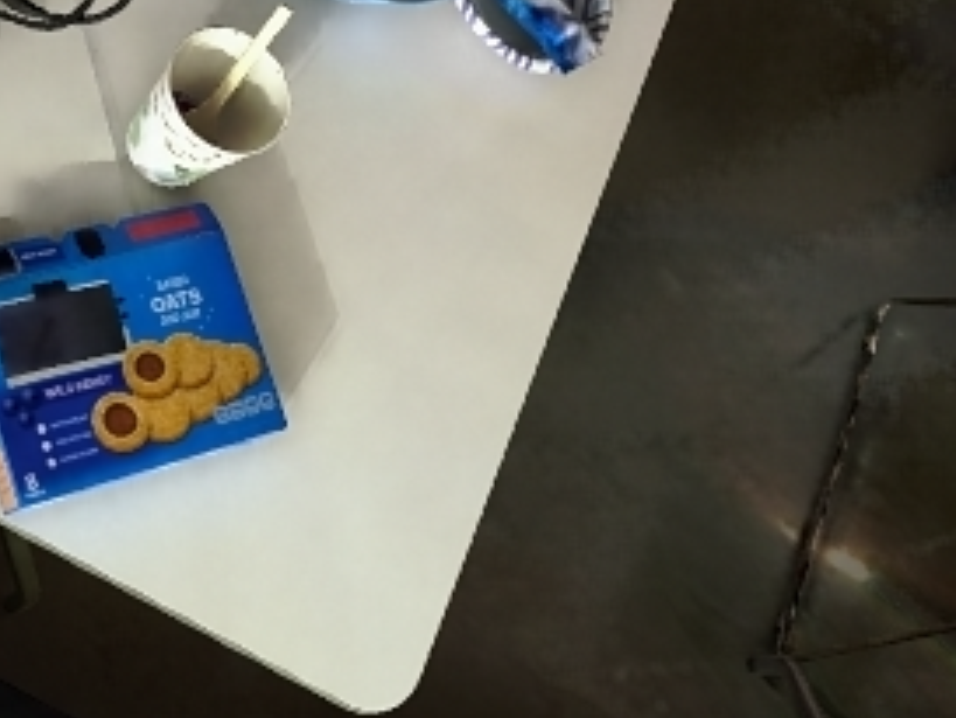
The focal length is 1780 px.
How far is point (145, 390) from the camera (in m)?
1.173
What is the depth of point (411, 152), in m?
1.355
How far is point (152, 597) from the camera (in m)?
1.188
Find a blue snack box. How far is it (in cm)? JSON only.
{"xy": [103, 327], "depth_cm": 116.8}
